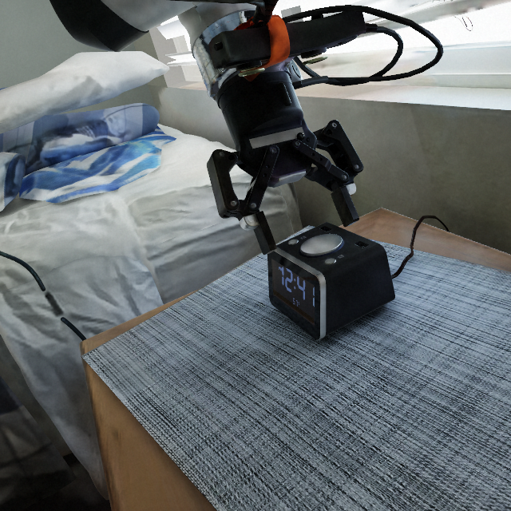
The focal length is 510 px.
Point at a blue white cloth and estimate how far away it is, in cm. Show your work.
Location: (106, 169)
Edge pixels: (26, 198), (161, 148)
Span in pixels = sqrt((161 - 26)^2 + (198 - 148)^2) = 144 px
True span: about 32.8 cm
Distance from the camera = focal length * true span / span in pixels = 510 * 32.8 / 144 = 116.2 cm
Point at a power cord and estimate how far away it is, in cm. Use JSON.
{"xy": [406, 259], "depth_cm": 52.4}
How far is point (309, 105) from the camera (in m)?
0.94
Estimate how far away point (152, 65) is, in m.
1.22
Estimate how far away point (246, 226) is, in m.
0.47
